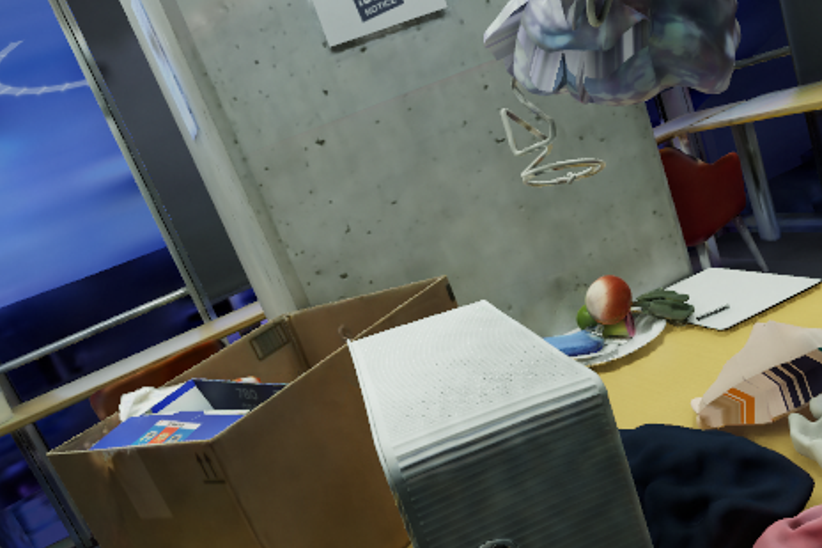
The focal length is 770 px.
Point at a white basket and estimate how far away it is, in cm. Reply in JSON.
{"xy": [509, 417], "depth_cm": 51.9}
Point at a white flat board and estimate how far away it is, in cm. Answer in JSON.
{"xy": [732, 291], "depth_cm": 136.1}
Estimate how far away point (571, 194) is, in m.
1.426
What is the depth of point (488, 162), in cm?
136.3
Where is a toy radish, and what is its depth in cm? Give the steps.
Location: (606, 305)
Edge pixels: (584, 298), (688, 303)
Apparent size = sqrt((688 - 584)**2 + (303 - 298)**2) = 104 px
True size ~ 18.4 cm
Distance = focal length * true size / apparent size = 770 * 18.4 / 104 = 136.2 cm
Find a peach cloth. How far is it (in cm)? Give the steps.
Location: (821, 359)
Edge pixels: (752, 327), (797, 411)
Apparent size = sqrt((797 - 752)**2 + (411 - 327)**2) = 95 px
True size ~ 10.7 cm
Distance = focal length * true size / apparent size = 770 * 10.7 / 95 = 86.7 cm
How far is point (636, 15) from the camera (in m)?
0.608
